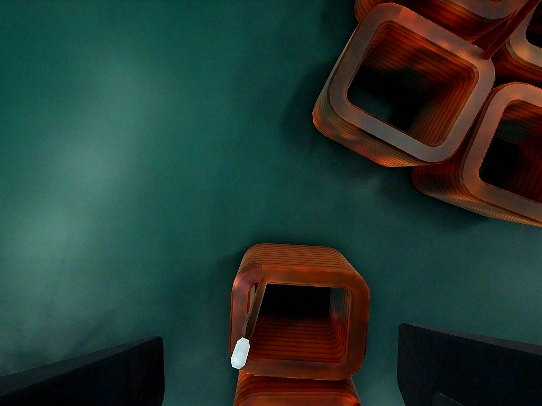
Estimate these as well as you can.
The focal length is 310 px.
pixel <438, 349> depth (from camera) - 5.1cm
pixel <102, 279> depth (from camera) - 8.9cm
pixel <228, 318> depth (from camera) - 9.0cm
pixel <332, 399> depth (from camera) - 6.7cm
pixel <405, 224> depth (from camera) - 8.6cm
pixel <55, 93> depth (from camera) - 8.4cm
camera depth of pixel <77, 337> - 9.1cm
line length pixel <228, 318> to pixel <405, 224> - 5.7cm
